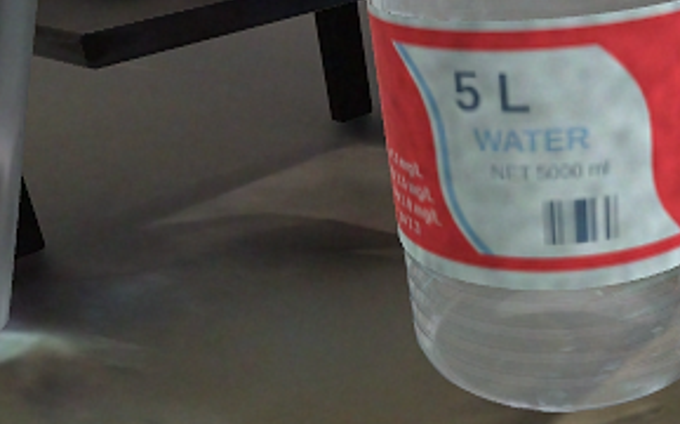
Comparing pixel [460, 196] and pixel [102, 64], the more distant object is pixel [102, 64].
Pixel [528, 116] has a depth from the camera of 36 centimetres.
The camera sees pixel [509, 224] at a depth of 39 centimetres.
The real-world distance between pixel [102, 64] and pixel [638, 48] is approximately 28 centimetres.
Looking through the camera, pixel [645, 116] is about 36 centimetres away.
The z-distance from the camera to pixel [638, 48] is 35 centimetres.
